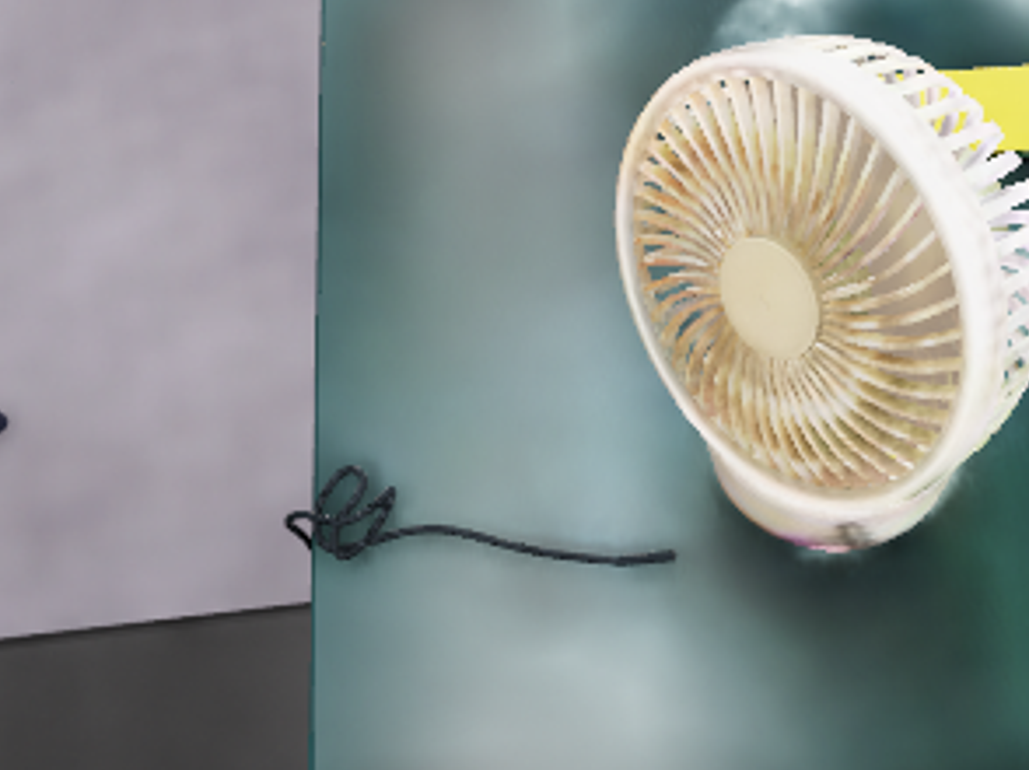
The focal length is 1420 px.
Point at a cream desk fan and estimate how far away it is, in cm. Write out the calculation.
Location: (845, 372)
Endpoints: (715, 52), (955, 469)
Size in the image = sqrt((955 - 715)^2 + (469 - 52)^2) = 481 px
Actual size ≈ 13.8 cm
Depth = focal length * actual size / size in the image = 1420 * 13.8 / 481 = 40.7 cm
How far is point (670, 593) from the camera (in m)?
0.58
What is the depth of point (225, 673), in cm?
105.7
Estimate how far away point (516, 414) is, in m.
0.63
